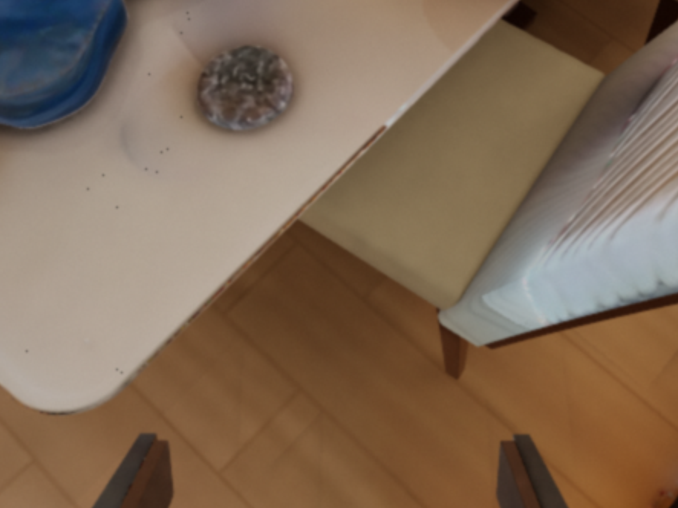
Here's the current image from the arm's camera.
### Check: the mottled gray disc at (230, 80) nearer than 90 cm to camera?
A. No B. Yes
B

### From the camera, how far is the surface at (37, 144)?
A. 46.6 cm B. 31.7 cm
A

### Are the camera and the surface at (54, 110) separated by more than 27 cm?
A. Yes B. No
A

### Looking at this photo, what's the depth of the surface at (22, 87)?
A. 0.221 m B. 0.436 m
B

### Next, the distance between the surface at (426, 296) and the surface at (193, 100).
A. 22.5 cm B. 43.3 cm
B

